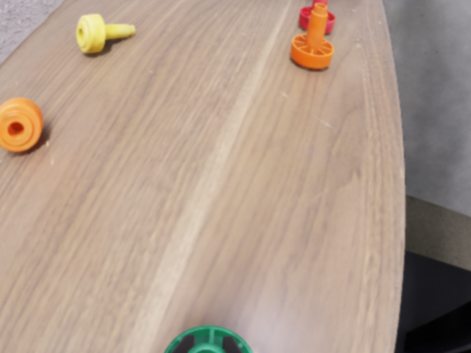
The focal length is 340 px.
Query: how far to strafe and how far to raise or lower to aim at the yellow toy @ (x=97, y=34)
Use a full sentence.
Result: Lining up the fingers on the yellow toy @ (x=97, y=34) means moving them 95 millimeters to the left and 125 millimeters up.
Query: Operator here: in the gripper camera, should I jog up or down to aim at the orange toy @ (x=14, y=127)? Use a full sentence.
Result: In the camera picture, the vertical way to aim at the orange toy @ (x=14, y=127) is up.
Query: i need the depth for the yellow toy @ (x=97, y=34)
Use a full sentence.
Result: In camera coordinates, the yellow toy @ (x=97, y=34) has a depth of 233 millimeters.
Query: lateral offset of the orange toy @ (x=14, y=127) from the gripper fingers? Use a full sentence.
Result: The TCP must translate sideways to align with the orange toy @ (x=14, y=127), by 130 millimeters to the left.
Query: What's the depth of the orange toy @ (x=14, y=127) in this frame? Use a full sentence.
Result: The distance between the camera and the orange toy @ (x=14, y=127) comes out to 190 millimeters.
